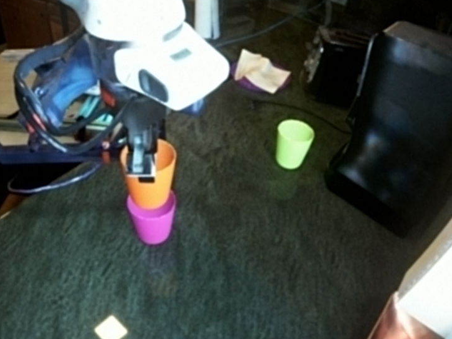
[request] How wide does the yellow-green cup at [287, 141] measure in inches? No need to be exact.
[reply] roughly 3 inches
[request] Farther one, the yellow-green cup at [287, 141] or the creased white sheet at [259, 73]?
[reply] the creased white sheet
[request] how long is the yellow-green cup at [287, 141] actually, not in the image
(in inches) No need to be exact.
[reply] roughly 4 inches
